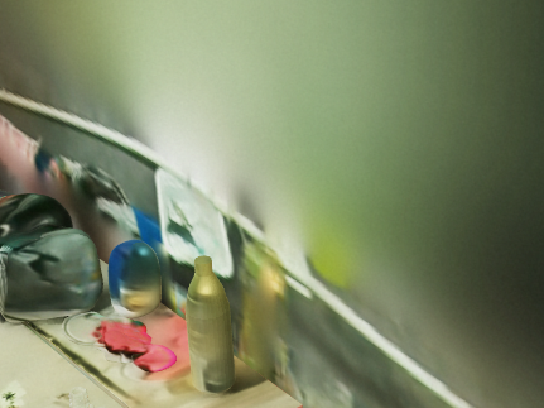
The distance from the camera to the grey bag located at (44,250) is 10 feet.
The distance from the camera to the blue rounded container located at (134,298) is 10 feet.
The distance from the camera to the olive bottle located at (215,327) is 9 feet.
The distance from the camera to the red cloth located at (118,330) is 10 feet.
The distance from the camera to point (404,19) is 8 feet.
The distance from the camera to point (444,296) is 8 feet.
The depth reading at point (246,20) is 9 feet.
